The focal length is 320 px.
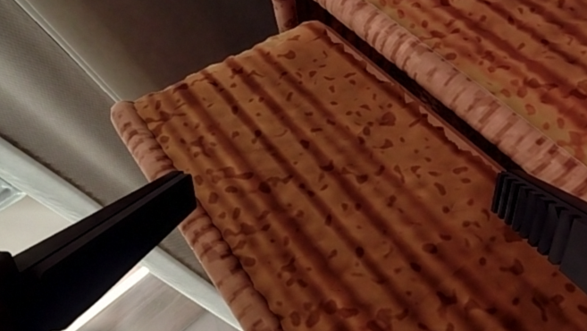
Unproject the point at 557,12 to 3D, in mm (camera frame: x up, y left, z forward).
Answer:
(69, -122, 144)

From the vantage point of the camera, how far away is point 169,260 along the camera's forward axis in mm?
563

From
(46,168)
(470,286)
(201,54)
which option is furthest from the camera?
(46,168)

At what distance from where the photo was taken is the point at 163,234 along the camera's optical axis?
8.4 centimetres

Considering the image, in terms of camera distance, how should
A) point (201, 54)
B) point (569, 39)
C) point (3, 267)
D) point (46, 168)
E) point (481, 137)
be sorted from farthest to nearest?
point (46, 168), point (201, 54), point (481, 137), point (569, 39), point (3, 267)

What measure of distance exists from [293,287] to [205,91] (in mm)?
104

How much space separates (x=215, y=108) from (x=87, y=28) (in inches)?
8.72

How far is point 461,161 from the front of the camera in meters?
0.13

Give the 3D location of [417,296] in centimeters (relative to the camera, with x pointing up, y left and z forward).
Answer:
(-4.9, -4.7, 11.0)

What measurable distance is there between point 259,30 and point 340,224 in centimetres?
33.7

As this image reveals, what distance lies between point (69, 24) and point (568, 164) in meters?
0.37

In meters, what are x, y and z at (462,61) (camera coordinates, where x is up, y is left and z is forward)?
(0.043, -0.073, 0.136)

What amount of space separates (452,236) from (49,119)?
0.45 metres

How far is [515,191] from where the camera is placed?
0.08 m

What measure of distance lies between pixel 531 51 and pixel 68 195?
52.3 centimetres

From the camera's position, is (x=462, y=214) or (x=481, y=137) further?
(x=481, y=137)

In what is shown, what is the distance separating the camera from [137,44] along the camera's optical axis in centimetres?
32.4

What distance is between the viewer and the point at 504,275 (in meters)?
0.11

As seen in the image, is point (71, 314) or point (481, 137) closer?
point (71, 314)

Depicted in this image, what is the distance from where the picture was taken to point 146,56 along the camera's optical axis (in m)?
0.33

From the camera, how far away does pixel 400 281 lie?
11.2cm

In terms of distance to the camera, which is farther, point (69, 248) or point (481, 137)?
point (481, 137)

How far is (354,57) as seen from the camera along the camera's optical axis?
16.5cm
